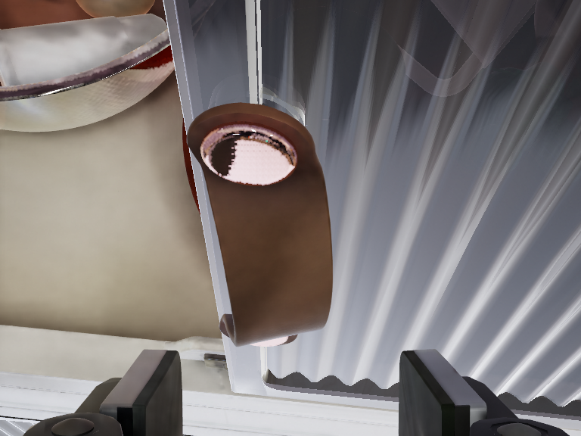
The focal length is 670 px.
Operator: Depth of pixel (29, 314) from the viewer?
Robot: 11.1 inches
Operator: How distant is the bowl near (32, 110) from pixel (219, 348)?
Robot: 5.0 inches
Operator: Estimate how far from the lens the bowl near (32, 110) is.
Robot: 10.6 inches
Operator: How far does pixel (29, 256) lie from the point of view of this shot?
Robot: 11.6 inches
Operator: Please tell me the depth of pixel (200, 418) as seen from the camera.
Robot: 10.1 inches
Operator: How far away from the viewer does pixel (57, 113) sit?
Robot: 11.0 inches
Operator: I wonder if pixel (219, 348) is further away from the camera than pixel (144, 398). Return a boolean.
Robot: true
